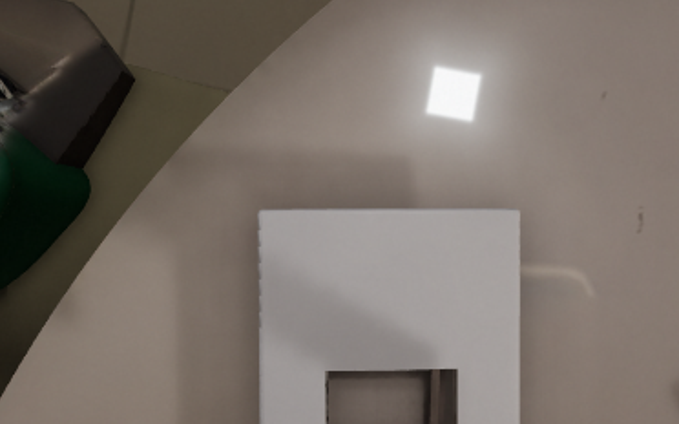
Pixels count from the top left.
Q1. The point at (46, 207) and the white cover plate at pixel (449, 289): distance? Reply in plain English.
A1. Straight-line distance, the point at (46, 207) to the white cover plate at pixel (449, 289): 46.8 cm.

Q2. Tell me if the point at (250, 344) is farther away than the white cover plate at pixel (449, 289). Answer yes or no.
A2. yes

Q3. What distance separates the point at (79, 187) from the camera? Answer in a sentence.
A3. The point at (79, 187) has a depth from the camera of 53.3 cm.

